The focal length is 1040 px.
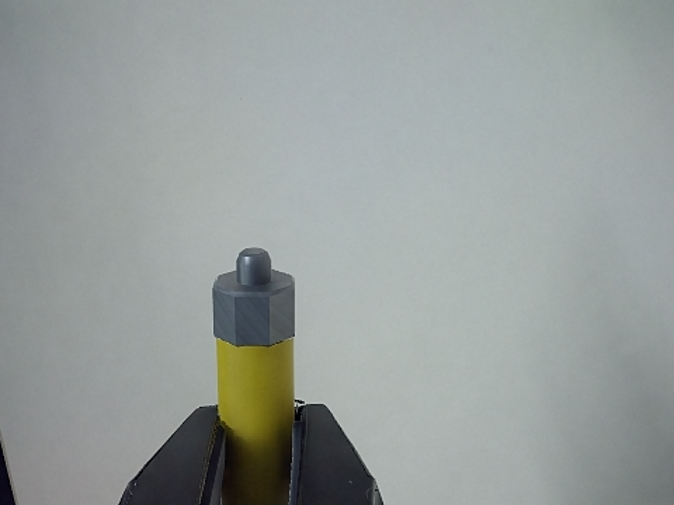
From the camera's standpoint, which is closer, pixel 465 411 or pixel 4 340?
pixel 465 411

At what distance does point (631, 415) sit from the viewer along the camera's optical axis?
0.553ft

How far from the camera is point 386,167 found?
0.642 ft

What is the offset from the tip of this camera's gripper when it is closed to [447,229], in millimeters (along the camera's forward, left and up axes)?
(62, -29, 24)

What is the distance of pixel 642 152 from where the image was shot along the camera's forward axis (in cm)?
16.9

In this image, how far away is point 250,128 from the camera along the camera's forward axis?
0.214 m

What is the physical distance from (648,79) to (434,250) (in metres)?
0.047

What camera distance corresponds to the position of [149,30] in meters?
0.231

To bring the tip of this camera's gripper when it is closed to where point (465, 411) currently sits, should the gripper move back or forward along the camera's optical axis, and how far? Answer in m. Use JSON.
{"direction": "forward", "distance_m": 0.060}

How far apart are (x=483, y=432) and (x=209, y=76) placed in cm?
9.5

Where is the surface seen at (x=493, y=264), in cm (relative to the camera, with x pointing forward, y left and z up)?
(18.3, -2.7, -0.2)

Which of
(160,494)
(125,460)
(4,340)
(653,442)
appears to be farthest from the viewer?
(4,340)

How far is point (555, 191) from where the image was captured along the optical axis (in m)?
0.177

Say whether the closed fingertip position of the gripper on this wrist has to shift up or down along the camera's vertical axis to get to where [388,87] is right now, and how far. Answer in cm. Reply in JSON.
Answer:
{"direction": "up", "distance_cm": 5.1}

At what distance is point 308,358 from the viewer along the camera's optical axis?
0.671ft

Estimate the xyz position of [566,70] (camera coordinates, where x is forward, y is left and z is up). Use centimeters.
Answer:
(17.6, -3.9, 3.1)

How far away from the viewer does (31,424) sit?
250 millimetres

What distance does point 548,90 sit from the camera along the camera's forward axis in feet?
0.584

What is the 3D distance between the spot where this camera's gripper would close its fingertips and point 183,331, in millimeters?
100

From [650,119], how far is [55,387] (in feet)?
0.493

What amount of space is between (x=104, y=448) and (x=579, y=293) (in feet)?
0.387

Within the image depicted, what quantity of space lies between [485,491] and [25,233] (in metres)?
0.132

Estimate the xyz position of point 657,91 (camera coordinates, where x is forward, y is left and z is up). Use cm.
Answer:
(16.8, -5.1, 2.6)

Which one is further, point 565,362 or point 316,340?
point 316,340

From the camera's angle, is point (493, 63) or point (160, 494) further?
point (493, 63)

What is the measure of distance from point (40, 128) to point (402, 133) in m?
0.102

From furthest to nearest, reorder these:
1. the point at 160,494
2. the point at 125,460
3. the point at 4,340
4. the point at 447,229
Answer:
the point at 4,340 → the point at 125,460 → the point at 447,229 → the point at 160,494
